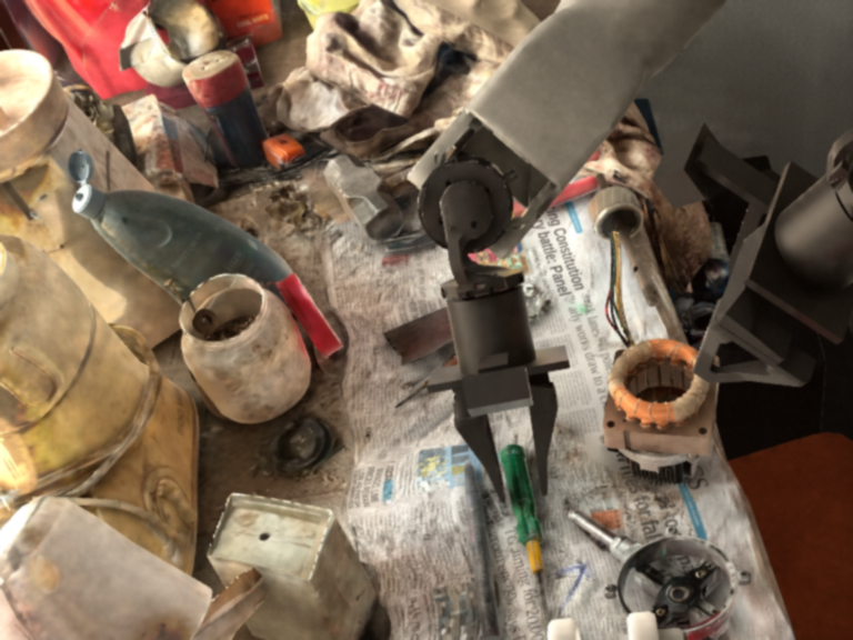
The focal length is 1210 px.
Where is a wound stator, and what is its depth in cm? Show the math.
Pixel: (696, 413)
Edges: (608, 390), (717, 401)
Size in pixels = sqrt((717 - 608)^2 + (401 - 390)^2) = 110 px
Real size ≈ 7.5 cm
Distance from the camera = focal length * real size / size in pixels = 1210 * 7.5 / 110 = 82.5 cm
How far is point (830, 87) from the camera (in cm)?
185.1
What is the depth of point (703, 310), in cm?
158.9
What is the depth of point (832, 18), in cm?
176.1
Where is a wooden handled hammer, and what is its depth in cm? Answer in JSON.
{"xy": [347, 181], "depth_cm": 115.2}
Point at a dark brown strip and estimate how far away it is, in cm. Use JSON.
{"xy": [410, 348], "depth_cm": 102.6}
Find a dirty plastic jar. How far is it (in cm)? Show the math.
Pixel: (250, 316)
Edges: (214, 276), (271, 418)
Size in pixels = sqrt((271 - 214)^2 + (418 - 276)^2) = 153 px
Real size ≈ 12.7 cm
Distance from the camera = focal length * real size / size in pixels = 1210 * 12.7 / 153 = 100.4 cm
